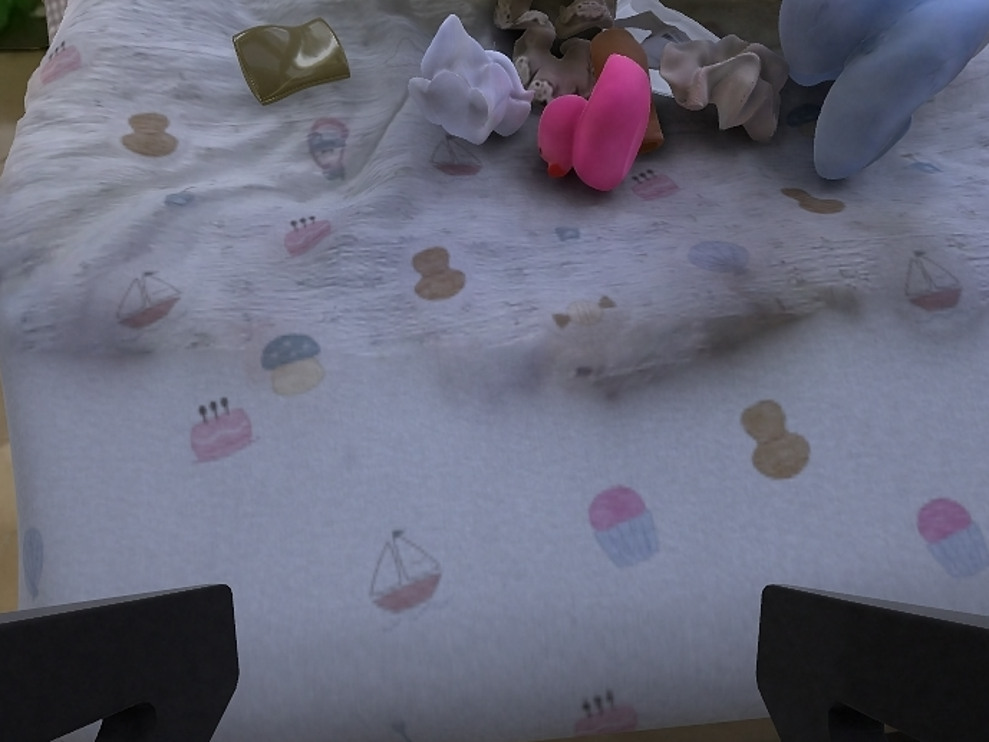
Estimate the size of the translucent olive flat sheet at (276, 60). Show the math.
Physical span ~ 4.9 cm
Opposite edges: (242, 71), (339, 40)
Span in the image = sqrt((339 - 242)**2 + (71 - 40)**2) = 102 px
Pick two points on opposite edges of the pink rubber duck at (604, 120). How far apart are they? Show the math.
Physical span ~ 4.4 cm
Opposite edges: (547, 104), (644, 132)
Span in the image = sqrt((644 - 547)**2 + (132 - 104)**2) = 101 px
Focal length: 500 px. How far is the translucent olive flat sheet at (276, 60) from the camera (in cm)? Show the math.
Distance = focal length * physical span / span in the image = 500 * 4.9 / 102 = 24.0 cm
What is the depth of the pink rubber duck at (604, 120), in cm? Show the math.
Distance = focal length * physical span / span in the image = 500 * 4.4 / 101 = 21.8 cm
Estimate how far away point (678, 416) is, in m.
0.173
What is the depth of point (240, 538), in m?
0.167
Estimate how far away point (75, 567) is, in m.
0.163
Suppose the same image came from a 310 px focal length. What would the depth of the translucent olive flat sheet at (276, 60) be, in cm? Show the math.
Distance = focal length * physical span / span in the image = 310 * 4.9 / 102 = 14.9 cm
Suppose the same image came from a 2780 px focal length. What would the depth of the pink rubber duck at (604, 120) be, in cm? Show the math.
Distance = focal length * physical span / span in the image = 2780 * 4.4 / 101 = 121.1 cm
